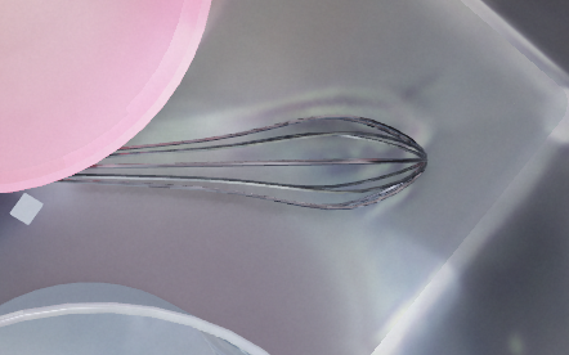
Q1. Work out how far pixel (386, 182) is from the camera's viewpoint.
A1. 42.0 centimetres

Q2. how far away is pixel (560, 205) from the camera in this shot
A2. 41.4 centimetres

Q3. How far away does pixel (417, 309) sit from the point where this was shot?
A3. 44.6 centimetres

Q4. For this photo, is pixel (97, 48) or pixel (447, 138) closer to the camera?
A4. Pixel (97, 48)

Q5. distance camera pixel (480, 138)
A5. 42.9 centimetres

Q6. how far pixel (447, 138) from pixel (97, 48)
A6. 19.5 centimetres

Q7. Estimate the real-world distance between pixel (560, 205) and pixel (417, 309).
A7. 9.4 centimetres

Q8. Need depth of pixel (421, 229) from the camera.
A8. 43.7 centimetres

